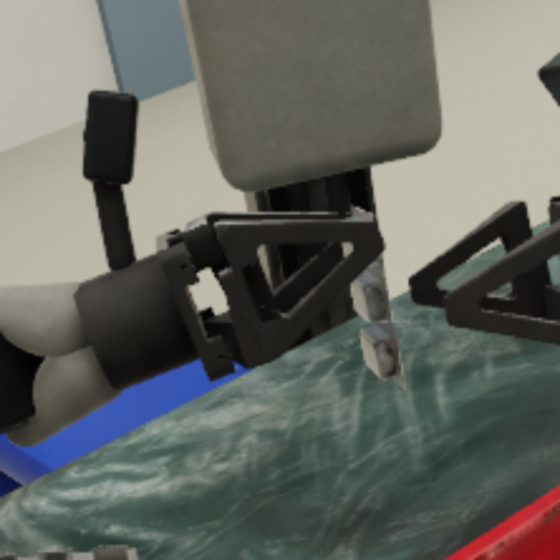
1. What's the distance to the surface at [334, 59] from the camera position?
Its depth is about 32.8 inches.
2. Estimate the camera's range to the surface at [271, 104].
It's 33.0 inches away.
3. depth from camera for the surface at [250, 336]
The camera is 21.5 inches from the surface at [250, 336].
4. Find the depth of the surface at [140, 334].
About 22.2 inches from the camera.
